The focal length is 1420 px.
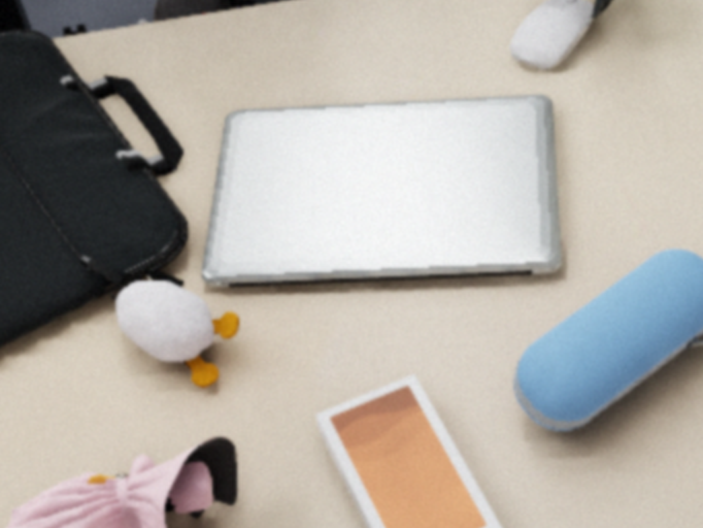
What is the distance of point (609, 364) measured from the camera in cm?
111.3

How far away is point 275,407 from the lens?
120.2cm

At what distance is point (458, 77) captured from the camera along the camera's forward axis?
4.755 feet

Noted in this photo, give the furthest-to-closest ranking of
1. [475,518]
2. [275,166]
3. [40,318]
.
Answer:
[275,166] → [40,318] → [475,518]

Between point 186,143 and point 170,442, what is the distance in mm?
361

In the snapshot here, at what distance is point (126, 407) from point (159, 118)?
0.353 meters

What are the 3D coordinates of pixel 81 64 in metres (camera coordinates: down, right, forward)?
(-0.209, -0.284, 1.534)

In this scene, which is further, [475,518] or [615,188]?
[615,188]

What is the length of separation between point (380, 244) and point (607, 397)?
0.896 ft

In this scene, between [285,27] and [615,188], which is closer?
[615,188]

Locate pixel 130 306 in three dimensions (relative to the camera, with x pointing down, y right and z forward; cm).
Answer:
(3.7, -18.8, 123.0)

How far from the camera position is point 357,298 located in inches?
50.03

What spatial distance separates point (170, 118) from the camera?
1461 mm

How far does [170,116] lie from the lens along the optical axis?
146.3cm

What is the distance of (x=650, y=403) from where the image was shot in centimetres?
115.5

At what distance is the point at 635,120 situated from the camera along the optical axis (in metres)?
1.377

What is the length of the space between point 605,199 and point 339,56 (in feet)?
1.122
